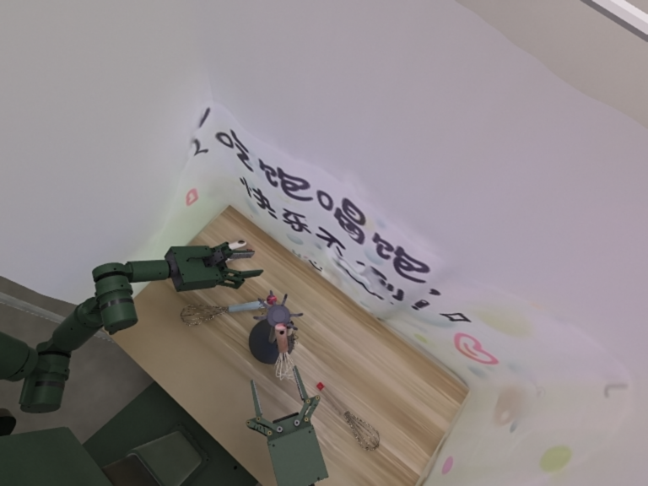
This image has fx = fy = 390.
The segment joining the dark grey utensil rack at (265, 337) and the beige handled whisk at (337, 403) has a length of 29.2 cm.
The segment joining the surface at (94, 306) and the surface at (369, 445) has a length of 80.3 cm.
The segment joining the surface at (310, 454) and the surface at (3, 465) has a length of 46.4 cm.
